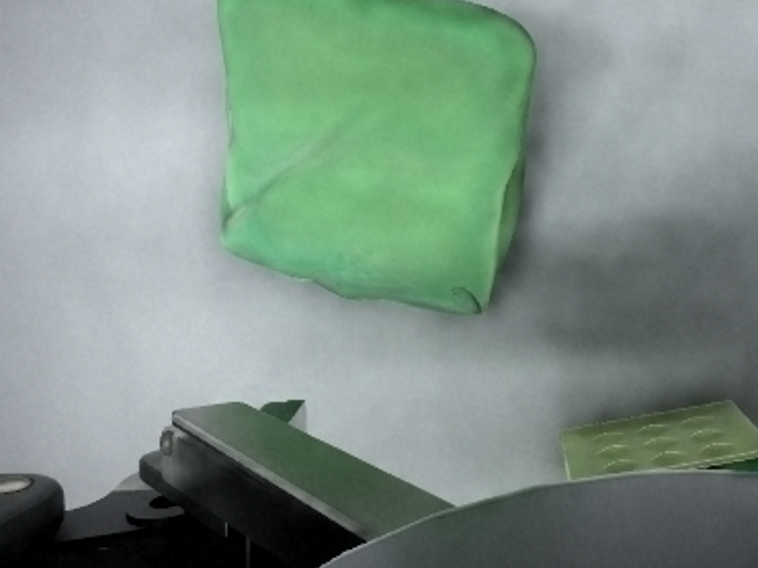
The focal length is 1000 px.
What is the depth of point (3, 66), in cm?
29.9
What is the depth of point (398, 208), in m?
0.269
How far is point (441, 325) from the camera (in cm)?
30.5
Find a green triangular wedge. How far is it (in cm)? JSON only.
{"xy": [357, 105], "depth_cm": 24.3}
